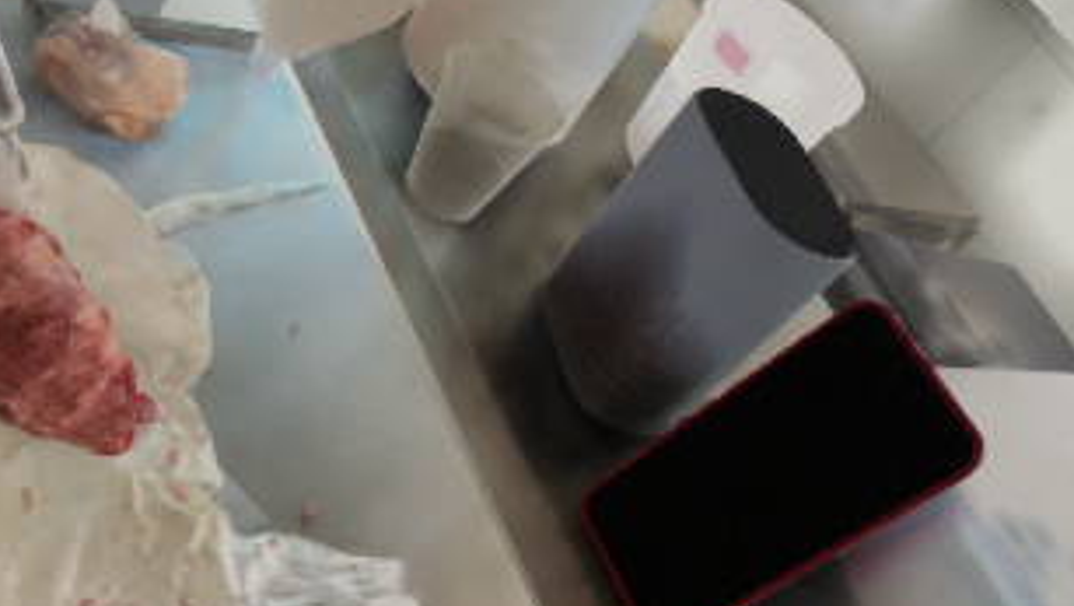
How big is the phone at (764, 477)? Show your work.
Actual size ≈ 15.6 cm
Endpoints: (610, 570), (937, 374)
Size in the image = √((937 - 610)² + (570 - 374)²) = 381 px
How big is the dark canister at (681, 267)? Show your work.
Actual size ≈ 15.6 cm
Endpoints: (569, 381), (802, 147)
Size in the image = √((802 - 569)² + (381 - 147)²) = 330 px
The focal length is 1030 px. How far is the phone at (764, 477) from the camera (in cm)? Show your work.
Depth = focal length × actual size / size in the image = 1030 × 15.6 / 381 = 42.2 cm
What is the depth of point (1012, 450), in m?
0.450
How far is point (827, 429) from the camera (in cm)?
40.8
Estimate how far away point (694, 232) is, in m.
0.444
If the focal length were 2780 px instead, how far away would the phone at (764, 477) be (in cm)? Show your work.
Depth = focal length × actual size / size in the image = 2780 × 15.6 / 381 = 113.8 cm
